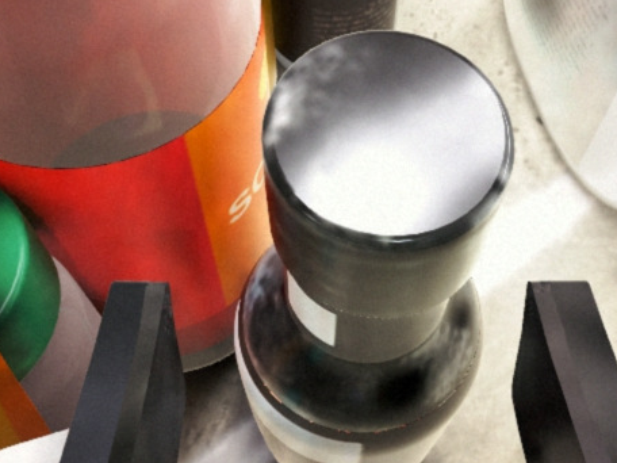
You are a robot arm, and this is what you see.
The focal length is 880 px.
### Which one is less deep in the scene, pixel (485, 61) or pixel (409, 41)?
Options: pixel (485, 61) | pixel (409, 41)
pixel (409, 41)

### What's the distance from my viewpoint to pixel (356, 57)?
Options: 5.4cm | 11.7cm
11.7cm

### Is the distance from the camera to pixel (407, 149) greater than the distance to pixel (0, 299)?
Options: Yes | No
No

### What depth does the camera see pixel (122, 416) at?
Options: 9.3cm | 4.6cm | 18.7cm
9.3cm

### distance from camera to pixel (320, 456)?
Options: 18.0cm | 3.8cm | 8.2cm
18.0cm

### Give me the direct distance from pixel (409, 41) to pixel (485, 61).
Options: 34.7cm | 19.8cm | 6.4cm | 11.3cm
19.8cm

